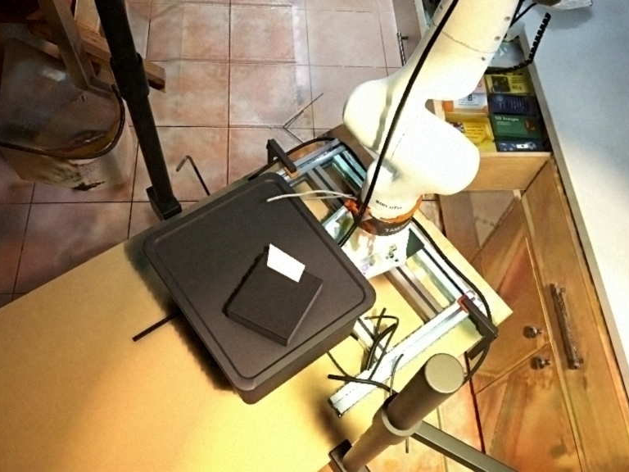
[request] How far away from the viewer does pixel <158, 398> sit?
[reply] 113 cm
[request] Estimate the distance from the camera to the flat black box at <278, 286>.
[reply] 99 cm
[request] I'd like the distance from the camera to pixel <124, 364>.
[reply] 116 cm
